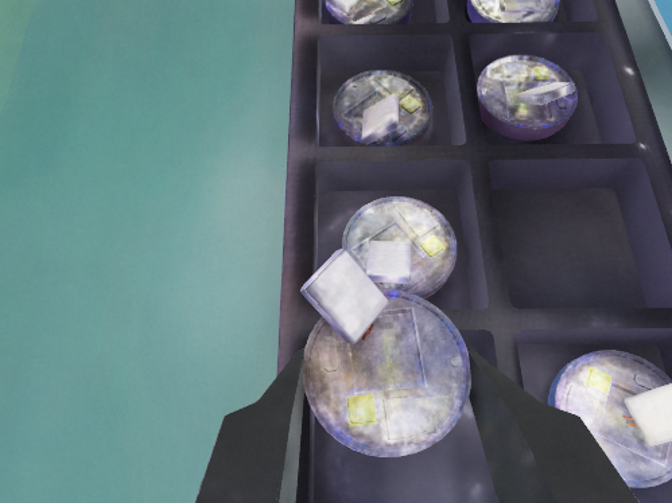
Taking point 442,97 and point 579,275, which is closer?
point 579,275

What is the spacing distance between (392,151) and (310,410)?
0.099 metres

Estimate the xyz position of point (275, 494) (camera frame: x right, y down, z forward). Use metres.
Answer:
(-0.009, 0.037, 0.061)

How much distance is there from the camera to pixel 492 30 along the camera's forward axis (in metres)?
0.197

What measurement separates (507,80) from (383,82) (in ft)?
0.178

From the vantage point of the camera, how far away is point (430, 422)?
0.098m

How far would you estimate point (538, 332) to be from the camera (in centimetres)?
13.6

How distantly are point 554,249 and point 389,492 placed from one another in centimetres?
10.9

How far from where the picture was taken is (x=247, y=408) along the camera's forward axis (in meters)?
0.080

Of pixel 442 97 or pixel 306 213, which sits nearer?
pixel 306 213

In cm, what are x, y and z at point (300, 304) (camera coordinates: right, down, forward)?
(-1.1, 1.9, 13.9)

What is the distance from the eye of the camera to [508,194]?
0.179 m

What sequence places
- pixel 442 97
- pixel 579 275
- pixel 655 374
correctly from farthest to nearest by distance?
pixel 442 97
pixel 579 275
pixel 655 374

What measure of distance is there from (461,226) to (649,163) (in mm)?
70

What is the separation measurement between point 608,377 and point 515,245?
0.057 meters

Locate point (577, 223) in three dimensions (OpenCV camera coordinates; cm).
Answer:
(9.6, -0.9, 17.2)

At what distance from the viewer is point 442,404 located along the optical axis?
0.328 feet

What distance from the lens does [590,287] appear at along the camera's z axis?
0.159 meters

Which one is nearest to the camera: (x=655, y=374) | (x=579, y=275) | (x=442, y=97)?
(x=655, y=374)

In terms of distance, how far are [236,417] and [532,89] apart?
18.3cm

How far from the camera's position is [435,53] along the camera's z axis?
0.205m

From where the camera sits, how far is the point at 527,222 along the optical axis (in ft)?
0.566

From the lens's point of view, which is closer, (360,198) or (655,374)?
(655,374)
